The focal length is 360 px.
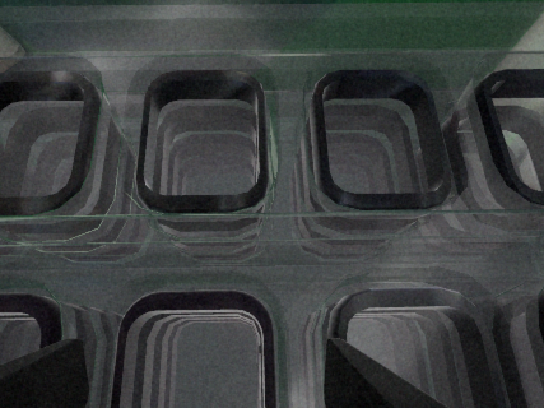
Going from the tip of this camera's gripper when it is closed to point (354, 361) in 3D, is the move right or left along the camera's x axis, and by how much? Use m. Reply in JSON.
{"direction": "right", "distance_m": 0.027}

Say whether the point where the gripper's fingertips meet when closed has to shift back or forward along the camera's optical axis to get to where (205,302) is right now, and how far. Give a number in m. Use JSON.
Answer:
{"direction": "forward", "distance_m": 0.018}

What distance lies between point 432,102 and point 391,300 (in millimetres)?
66

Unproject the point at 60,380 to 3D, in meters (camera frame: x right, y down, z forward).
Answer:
(-0.038, 0.032, 0.061)

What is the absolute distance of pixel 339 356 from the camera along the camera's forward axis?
62 millimetres

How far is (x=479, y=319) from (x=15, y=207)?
129 millimetres

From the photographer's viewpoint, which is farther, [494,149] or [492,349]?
[494,149]

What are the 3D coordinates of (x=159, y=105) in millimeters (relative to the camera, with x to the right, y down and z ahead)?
(-39, -34, 120)

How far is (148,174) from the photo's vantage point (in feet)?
0.35

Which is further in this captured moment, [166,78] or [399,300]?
[166,78]

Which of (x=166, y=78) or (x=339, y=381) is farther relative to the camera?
(x=166, y=78)

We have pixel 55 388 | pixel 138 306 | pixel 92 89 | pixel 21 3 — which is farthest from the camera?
pixel 21 3

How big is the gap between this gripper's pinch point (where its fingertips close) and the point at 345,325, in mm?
38

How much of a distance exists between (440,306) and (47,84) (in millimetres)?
137

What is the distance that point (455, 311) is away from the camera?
0.10m

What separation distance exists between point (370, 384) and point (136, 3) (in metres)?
0.26

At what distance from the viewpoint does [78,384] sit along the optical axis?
0.223 ft

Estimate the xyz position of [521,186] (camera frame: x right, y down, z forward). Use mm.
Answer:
(73, -5, 109)

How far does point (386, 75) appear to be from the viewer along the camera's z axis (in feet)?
0.40

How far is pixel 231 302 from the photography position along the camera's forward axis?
3.60 inches

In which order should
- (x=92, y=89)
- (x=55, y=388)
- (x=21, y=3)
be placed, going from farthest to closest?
(x=21, y=3) → (x=92, y=89) → (x=55, y=388)

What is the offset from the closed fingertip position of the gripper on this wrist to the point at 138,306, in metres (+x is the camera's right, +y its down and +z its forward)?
(-0.021, -0.007, 0.017)

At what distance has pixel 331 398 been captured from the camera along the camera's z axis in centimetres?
6.8

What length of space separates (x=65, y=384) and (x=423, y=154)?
0.12 metres

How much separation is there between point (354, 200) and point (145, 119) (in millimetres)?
69

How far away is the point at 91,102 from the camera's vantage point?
110mm

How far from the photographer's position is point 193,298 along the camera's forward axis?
3.59 inches
